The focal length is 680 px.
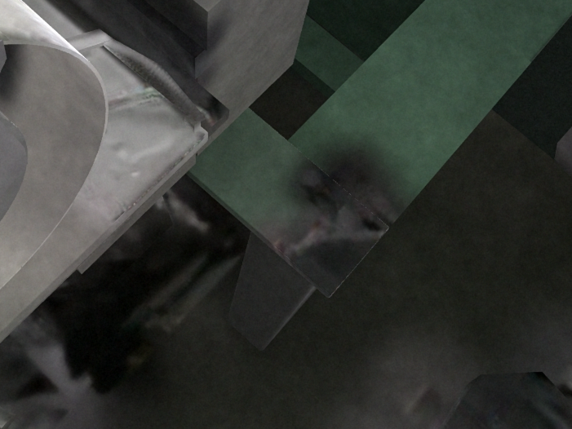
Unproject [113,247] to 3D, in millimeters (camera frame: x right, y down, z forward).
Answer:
(-344, 66, 1357)

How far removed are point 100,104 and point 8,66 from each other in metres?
0.07

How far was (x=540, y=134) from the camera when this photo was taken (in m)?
1.62

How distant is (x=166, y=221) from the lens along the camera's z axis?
139.7 centimetres

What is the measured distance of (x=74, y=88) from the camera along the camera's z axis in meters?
0.32

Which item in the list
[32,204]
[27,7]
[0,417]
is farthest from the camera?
[0,417]

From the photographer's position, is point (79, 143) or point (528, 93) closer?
point (79, 143)

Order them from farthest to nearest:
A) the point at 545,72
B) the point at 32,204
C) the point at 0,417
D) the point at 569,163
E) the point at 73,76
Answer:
the point at 545,72
the point at 0,417
the point at 32,204
the point at 73,76
the point at 569,163

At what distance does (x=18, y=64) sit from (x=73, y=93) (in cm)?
4.1

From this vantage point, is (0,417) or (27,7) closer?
(27,7)

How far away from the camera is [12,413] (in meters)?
1.31

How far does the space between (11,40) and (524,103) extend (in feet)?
4.96

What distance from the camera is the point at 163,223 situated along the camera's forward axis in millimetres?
1393

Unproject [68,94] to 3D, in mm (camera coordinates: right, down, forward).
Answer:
(-106, -59, 332)

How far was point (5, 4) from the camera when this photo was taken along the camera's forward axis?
244 millimetres

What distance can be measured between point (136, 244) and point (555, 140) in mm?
988

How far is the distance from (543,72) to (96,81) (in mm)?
1352

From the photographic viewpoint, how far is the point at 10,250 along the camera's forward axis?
37.3cm

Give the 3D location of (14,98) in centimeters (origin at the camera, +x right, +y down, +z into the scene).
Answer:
(-14.3, -6.1, 35.9)

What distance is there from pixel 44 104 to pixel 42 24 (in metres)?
0.10

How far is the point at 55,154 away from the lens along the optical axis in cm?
36.0

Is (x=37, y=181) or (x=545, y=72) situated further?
(x=545, y=72)

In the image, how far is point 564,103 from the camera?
1489 mm
